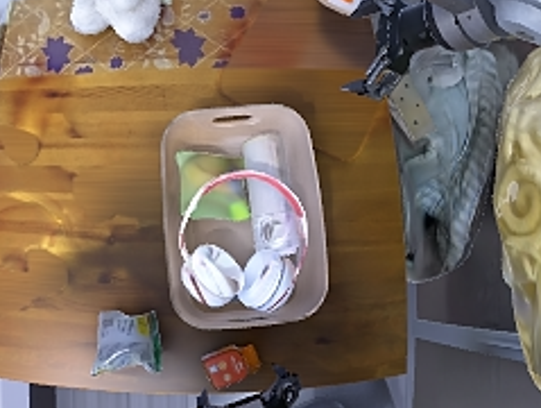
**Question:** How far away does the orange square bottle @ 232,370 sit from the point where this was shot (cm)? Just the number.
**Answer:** 61

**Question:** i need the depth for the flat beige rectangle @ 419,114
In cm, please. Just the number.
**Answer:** 82

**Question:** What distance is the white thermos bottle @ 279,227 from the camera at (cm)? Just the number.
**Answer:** 63

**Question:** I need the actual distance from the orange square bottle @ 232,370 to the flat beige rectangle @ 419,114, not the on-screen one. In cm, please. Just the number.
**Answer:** 58

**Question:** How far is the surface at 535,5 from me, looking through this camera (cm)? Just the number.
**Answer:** 28

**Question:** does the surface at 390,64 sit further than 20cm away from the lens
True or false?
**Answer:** true

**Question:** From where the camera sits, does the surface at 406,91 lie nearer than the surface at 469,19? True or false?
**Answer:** false

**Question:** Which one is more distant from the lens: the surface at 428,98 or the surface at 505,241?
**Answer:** surface at 428,98

